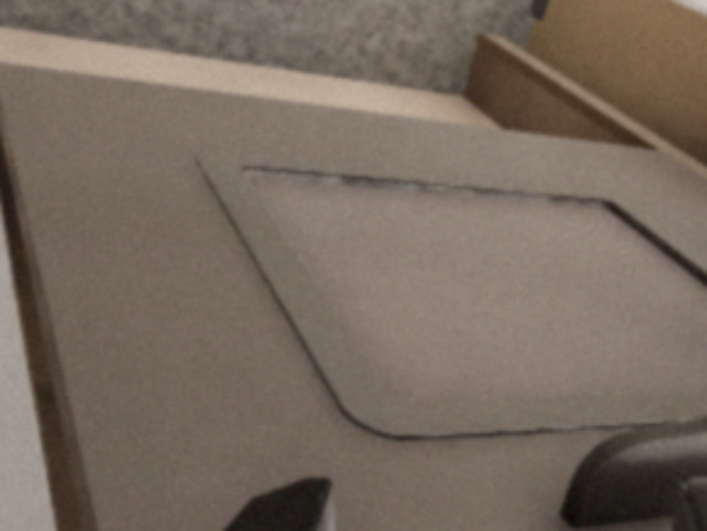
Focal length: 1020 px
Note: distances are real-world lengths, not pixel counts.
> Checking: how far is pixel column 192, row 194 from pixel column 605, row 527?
Approximately 0.181 m.
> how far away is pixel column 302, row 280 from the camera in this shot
Approximately 0.304 m.
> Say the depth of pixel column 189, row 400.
Approximately 0.240 m.
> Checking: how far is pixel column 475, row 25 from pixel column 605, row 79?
Approximately 0.127 m.
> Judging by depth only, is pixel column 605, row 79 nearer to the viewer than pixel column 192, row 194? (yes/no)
No.
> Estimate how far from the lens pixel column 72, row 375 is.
Approximately 0.240 m.
